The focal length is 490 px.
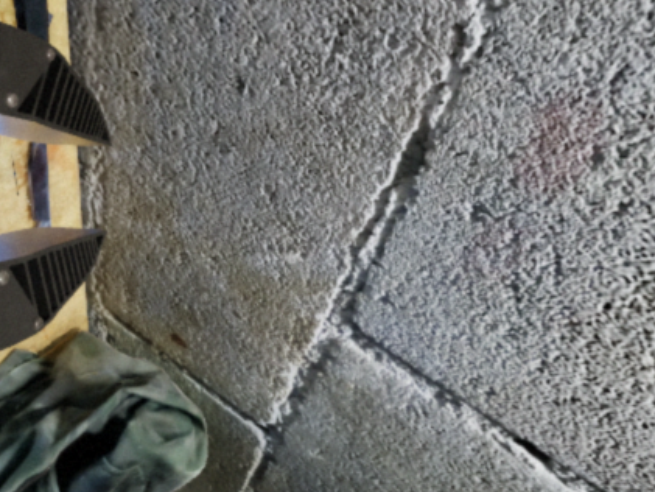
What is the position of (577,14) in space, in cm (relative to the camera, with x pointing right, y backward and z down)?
(8.8, -17.6, -8.4)

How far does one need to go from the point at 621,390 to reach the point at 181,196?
0.267 metres

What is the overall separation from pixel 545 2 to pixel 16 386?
43.9 cm

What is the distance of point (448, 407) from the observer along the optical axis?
321 mm

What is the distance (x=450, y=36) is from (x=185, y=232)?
0.741 feet

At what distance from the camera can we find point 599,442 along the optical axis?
28.1cm

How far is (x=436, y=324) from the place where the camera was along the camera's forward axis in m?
0.288

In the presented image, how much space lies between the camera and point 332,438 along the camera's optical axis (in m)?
0.399

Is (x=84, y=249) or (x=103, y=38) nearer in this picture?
(x=84, y=249)

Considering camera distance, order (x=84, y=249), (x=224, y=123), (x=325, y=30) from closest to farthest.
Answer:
(x=84, y=249)
(x=325, y=30)
(x=224, y=123)

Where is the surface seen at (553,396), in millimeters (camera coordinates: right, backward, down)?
(113, -278, 74)

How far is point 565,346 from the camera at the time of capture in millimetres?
258

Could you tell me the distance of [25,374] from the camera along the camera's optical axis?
0.395m

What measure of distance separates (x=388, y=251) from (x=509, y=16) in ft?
0.431

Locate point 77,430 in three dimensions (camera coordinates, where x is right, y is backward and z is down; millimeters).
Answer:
(-185, -363, 133)

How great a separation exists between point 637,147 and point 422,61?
0.284 ft

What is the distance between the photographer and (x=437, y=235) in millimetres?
255

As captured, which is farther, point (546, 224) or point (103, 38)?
point (103, 38)

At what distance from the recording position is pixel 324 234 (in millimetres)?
288

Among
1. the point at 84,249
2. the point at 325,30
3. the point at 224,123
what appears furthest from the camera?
the point at 224,123

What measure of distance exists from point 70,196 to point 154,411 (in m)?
0.184

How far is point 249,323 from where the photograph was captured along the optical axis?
369 mm

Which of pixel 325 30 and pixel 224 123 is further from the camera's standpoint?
pixel 224 123
